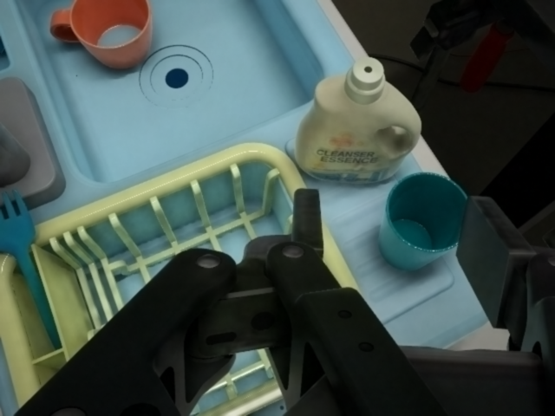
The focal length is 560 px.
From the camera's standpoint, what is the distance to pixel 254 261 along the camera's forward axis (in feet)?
0.425

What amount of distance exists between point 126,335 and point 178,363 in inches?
0.51

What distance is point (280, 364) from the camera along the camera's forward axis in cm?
12.2

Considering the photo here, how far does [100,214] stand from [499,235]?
23.6cm

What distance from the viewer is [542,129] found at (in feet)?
1.959

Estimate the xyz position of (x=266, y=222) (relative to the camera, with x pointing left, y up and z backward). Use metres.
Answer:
(0.007, -0.010, -0.384)

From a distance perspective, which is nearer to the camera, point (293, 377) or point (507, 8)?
point (293, 377)

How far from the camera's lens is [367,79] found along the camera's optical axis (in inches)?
9.65

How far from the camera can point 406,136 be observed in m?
0.299

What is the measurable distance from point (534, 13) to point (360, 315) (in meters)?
0.341

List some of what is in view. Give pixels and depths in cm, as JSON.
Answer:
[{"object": "teal toy tumbler", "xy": [421, 229], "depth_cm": 31.6}, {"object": "yellow-green dish rack", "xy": [22, 348], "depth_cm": 28.9}, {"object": "orange mug", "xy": [114, 14], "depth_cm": 43.6}]

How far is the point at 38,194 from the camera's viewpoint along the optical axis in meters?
0.316

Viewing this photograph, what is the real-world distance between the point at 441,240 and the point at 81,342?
205 mm

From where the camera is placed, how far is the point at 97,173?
393mm

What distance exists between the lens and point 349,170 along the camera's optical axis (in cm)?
31.0

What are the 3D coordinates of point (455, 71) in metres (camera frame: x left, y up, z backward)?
(-0.401, 0.307, -1.258)

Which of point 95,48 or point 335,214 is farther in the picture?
point 95,48

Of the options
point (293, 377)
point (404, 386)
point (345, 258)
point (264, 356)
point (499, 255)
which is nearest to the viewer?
point (404, 386)
